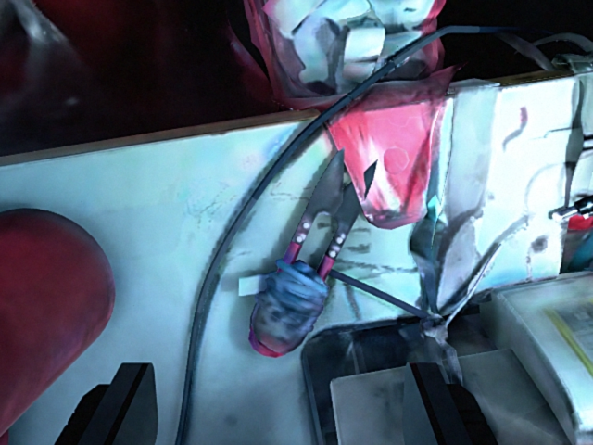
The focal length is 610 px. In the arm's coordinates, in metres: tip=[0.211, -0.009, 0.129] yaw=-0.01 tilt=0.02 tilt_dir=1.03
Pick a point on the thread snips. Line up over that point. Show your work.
Thread snips: at (284, 303)
Spot straight below the gripper: (285, 210)
Gap right in the picture ≈ 0.000 m
Gap up in the picture ≈ -0.044 m
Picture right, in the arm's axes = (cos(yaw), sin(yaw)) = (cos(-0.01), sin(-0.01)) = (1.000, -0.010)
Picture up, in the arm's axes = (-sin(yaw), cos(yaw)) = (0.010, 1.000)
Move = gap right × picture right + gap up × picture up = 0.000 × (1.000, -0.010) + (-0.044) × (0.010, 1.000) = (0.000, -0.044) m
Goal = tip + move = (0.211, -0.009) + (0.000, -0.044) = (0.211, -0.053) m
Length of the move = √(0.000² + (-0.044)²) = 0.044 m
Lined up before moving (within 0.02 m)? 0.044 ≥ 0.02, so no
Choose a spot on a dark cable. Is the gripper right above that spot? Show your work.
Dark cable: at (221, 247)
Spot straight below the gripper: (285, 210)
Gap right in the picture ≈ -0.033 m
Gap up in the picture ≈ -0.018 m
Picture right, in the arm's axes = (cos(yaw), sin(yaw)) = (cos(-0.01), sin(-0.01)) = (1.000, -0.010)
Picture up, in the arm's axes = (-sin(yaw), cos(yaw)) = (0.010, 1.000)
Move = gap right × picture right + gap up × picture up = -0.033 × (1.000, -0.010) + (-0.018) × (0.010, 1.000) = (-0.033, -0.018) m
Goal = tip + move = (0.211, -0.009) + (-0.033, -0.018) = (0.178, -0.027) m
Length of the move = √((-0.033)² + (-0.018)²) = 0.038 m
Lined up (within 0.02 m)? 0.038 ≥ 0.02, so no
